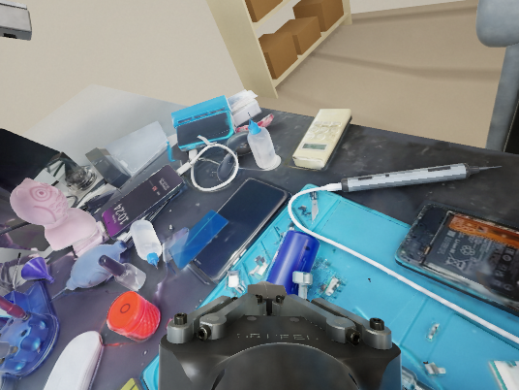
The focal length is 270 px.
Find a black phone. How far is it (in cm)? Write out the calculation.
Position in the image: (250, 203)
Edges: (200, 269), (272, 186)
Span in the image = sqrt((272 - 200)^2 + (269 - 186)^2) = 110 px
True span ≈ 14.8 cm
Distance = focal length * true span / span in the image = 270 * 14.8 / 110 = 36.3 cm
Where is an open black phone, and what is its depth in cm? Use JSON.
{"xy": [489, 252], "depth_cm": 23.9}
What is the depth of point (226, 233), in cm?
36.7
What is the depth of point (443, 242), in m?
0.258
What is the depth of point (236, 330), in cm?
11.6
